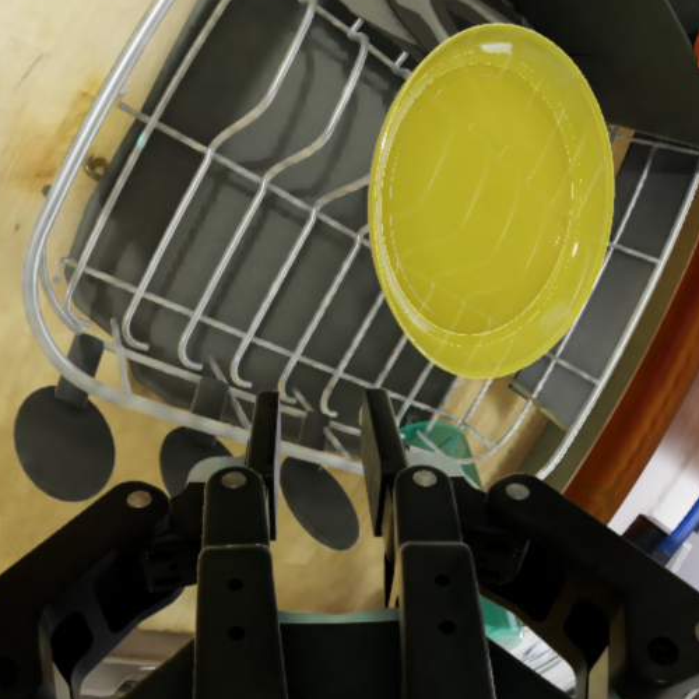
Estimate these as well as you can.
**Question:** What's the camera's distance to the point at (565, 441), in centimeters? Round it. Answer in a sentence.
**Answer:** The camera sees the point at (565, 441) at a depth of 32cm.

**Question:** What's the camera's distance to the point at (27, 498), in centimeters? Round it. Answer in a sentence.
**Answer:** The camera sees the point at (27, 498) at a depth of 29cm.

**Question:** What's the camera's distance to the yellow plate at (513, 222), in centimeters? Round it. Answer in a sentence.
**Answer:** The camera sees the yellow plate at (513, 222) at a depth of 28cm.

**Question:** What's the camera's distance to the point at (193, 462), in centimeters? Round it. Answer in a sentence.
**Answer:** The camera sees the point at (193, 462) at a depth of 20cm.

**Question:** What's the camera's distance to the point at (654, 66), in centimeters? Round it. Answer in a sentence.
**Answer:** The camera sees the point at (654, 66) at a depth of 23cm.

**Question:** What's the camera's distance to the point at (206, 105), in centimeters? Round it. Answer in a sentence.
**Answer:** The camera sees the point at (206, 105) at a depth of 24cm.

